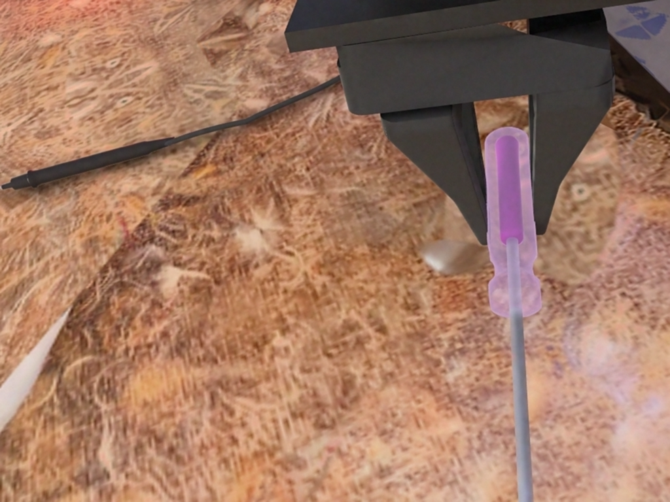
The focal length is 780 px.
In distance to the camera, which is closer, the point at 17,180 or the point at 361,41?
the point at 361,41

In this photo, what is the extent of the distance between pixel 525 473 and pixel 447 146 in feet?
0.304

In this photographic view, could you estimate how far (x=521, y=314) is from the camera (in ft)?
0.804

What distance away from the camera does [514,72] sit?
204 mm

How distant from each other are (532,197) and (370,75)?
79 mm

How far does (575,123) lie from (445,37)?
0.144 ft

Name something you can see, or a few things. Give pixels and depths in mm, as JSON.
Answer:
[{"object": "purple screwdriver", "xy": [520, 291], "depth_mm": 244}]

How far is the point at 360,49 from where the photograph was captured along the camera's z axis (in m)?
0.204

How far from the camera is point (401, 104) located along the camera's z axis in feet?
0.700

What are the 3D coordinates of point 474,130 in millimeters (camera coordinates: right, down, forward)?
(47, -41, 264)

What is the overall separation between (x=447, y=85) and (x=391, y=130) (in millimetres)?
19

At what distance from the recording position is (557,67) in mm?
201

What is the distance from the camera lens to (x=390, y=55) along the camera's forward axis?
8.05 inches

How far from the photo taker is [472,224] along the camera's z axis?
26.1cm

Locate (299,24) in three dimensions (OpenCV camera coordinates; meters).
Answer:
(-0.009, -0.060, 0.205)

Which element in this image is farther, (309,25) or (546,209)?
(546,209)

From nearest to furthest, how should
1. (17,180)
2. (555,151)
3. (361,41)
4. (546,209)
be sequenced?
(361,41) → (555,151) → (546,209) → (17,180)

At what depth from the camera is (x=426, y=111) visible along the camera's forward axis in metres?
0.214
